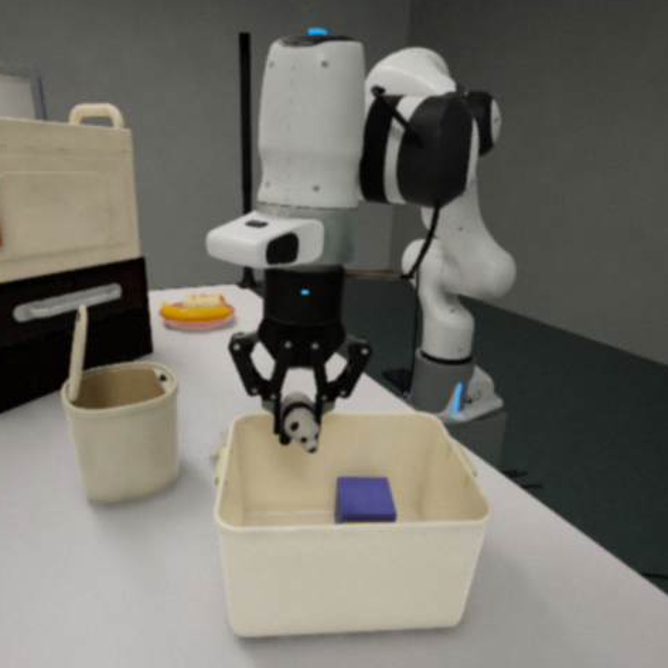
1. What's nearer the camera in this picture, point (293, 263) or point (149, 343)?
point (293, 263)
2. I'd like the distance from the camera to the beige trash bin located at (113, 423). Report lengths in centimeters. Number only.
54.4
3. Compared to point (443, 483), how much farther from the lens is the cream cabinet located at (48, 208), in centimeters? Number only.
25.4
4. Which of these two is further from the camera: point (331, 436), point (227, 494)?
point (331, 436)
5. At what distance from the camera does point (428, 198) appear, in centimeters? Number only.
43.4
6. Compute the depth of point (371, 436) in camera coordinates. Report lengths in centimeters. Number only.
56.7
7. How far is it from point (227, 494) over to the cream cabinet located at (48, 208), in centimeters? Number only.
61.5
